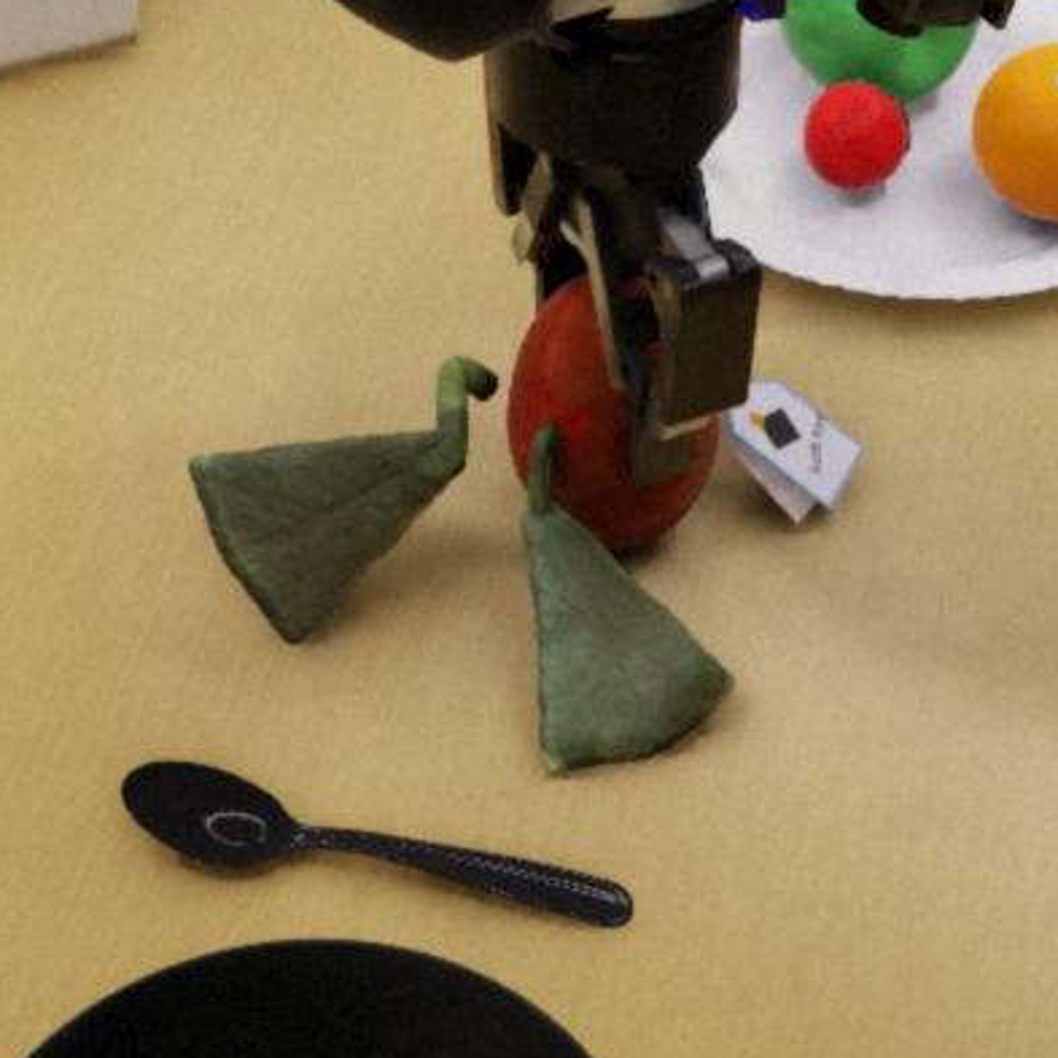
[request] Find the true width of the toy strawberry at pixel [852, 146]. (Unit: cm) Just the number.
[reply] 4.1
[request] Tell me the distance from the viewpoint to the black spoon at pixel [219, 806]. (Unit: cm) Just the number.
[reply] 75.8
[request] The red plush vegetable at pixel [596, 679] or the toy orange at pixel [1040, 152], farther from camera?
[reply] toy orange
